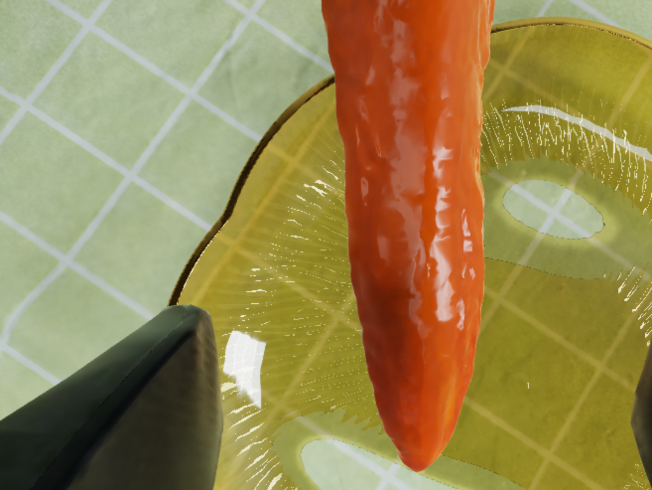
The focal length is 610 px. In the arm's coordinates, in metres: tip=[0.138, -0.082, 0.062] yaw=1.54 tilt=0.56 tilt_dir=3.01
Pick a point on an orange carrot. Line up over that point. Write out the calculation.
Orange carrot: pixel (419, 325)
Going straight down, the gripper lands at: (404, 354)
Gap right in the picture ≈ 0.002 m
Gap up in the picture ≈ 0.005 m
Picture right, in the arm's axes = (cos(yaw), sin(yaw)) = (cos(1.54), sin(1.54)) = (0.031, 1.000)
Picture up, in the arm's axes = (-sin(yaw), cos(yaw)) = (-1.000, 0.031)
Move = gap right × picture right + gap up × picture up = 0.002 × (0.031, 1.000) + 0.005 × (-1.000, 0.031) = (-0.005, 0.002) m
Target = tip + move = (0.138, -0.082) + (-0.005, 0.002) = (0.133, -0.080) m
Distance to move = √((-0.005)² + 0.002²) = 0.005 m
Lined up before moving (within 0.02 m)? 0.005 < 0.02, so yes
